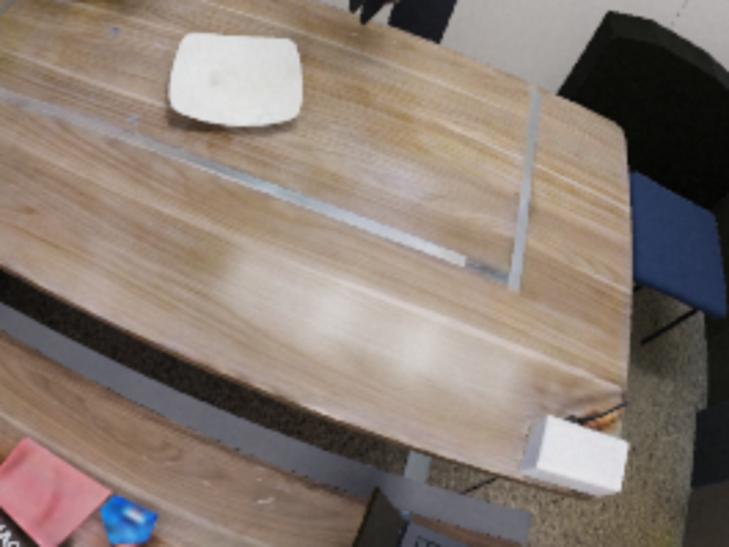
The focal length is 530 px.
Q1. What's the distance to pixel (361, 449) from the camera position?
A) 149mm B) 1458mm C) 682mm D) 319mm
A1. B) 1458mm

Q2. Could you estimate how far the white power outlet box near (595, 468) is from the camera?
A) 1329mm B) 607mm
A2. B) 607mm

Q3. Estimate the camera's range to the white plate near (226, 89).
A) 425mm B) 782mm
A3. B) 782mm

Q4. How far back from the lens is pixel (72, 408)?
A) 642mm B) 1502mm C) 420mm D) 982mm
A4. A) 642mm

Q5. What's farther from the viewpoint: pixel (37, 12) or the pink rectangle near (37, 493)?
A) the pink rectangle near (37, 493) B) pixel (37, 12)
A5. B) pixel (37, 12)

